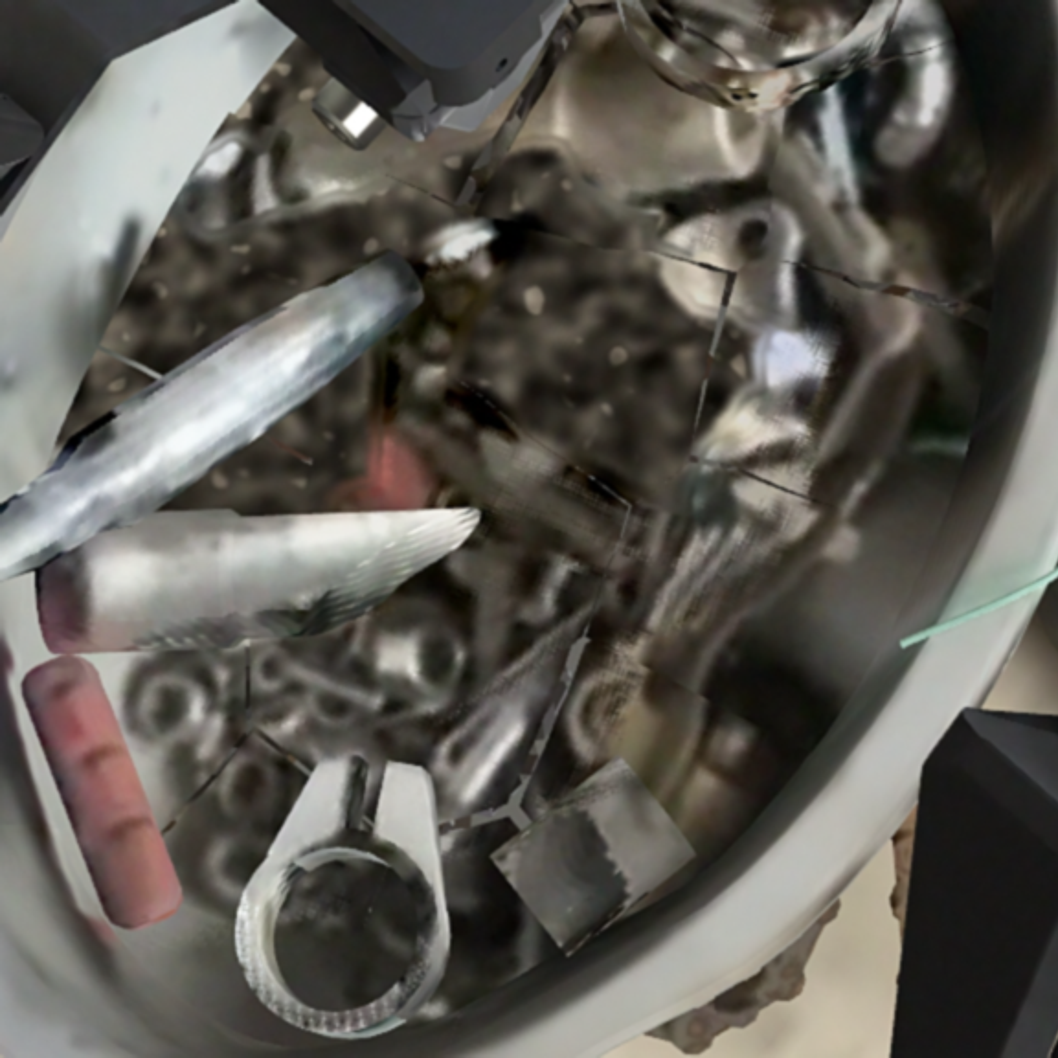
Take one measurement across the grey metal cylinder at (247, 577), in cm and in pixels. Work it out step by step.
Physical size: about 6.6 cm
Opposite edges: (34, 585), (416, 571)
Apparent size = sqrt((416 - 34)^2 + (585 - 571)^2) = 382 px
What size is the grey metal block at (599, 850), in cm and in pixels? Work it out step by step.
Physical size: about 2.8 cm
Opposite edges: (527, 907), (659, 803)
Apparent size = sqrt((659 - 527)^2 + (907 - 803)^2) = 168 px
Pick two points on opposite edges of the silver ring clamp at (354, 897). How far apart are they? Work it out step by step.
Physical size: about 3.4 cm
Opposite edges: (252, 879), (447, 914)
Apparent size = sqrt((447 - 252)^2 + (914 - 879)^2) = 198 px
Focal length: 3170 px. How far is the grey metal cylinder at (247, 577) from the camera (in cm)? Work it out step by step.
Depth = focal length * physical size / apparent size = 3170 * 6.6 / 382 = 54.8 cm
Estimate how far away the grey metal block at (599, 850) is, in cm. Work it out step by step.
Depth = focal length * physical size / apparent size = 3170 * 2.8 / 168 = 52.8 cm
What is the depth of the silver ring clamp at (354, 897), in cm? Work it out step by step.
Depth = focal length * physical size / apparent size = 3170 * 3.4 / 198 = 54.4 cm
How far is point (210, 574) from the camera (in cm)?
54.6
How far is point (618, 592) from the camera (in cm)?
56.5
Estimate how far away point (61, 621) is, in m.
0.549
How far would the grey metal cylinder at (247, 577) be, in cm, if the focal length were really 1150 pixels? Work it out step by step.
Depth = focal length * physical size / apparent size = 1150 * 6.6 / 382 = 19.9 cm
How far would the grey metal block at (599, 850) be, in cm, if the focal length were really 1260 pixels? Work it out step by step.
Depth = focal length * physical size / apparent size = 1260 * 2.8 / 168 = 21.0 cm
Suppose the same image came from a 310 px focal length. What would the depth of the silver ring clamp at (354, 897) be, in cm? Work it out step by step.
Depth = focal length * physical size / apparent size = 310 * 3.4 / 198 = 5.3 cm
